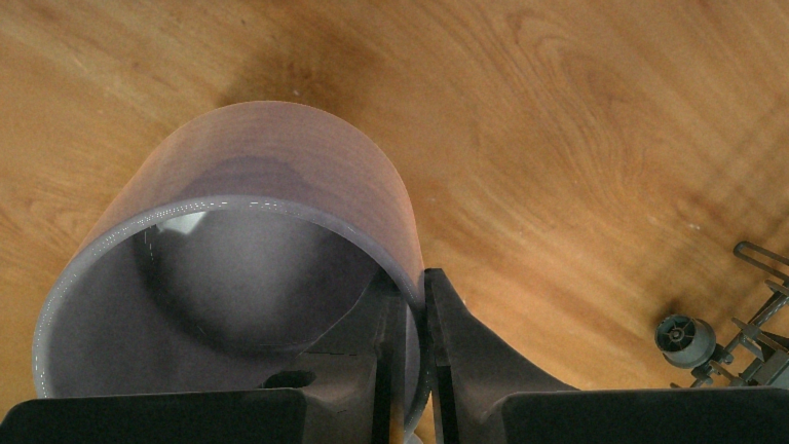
Query: The grey wire dish rack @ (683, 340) within 40 centimeters of the fingers' ends? Yes or no?
Result: Yes
